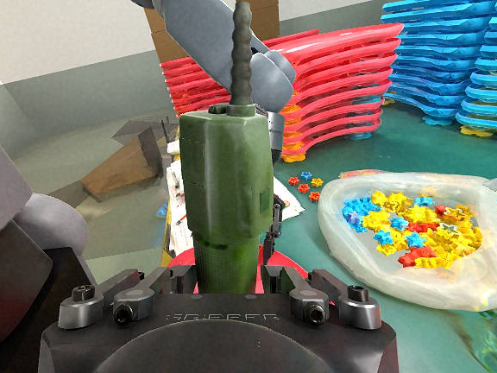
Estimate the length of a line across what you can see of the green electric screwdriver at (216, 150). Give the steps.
True span ≈ 4.5 cm
Edge pixels: (180, 154), (270, 145)
Apparent span = √((270 − 180)² + (154 − 145)²) = 90 px
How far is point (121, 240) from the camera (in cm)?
155.4
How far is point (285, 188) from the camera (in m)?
0.557
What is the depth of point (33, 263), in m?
0.257
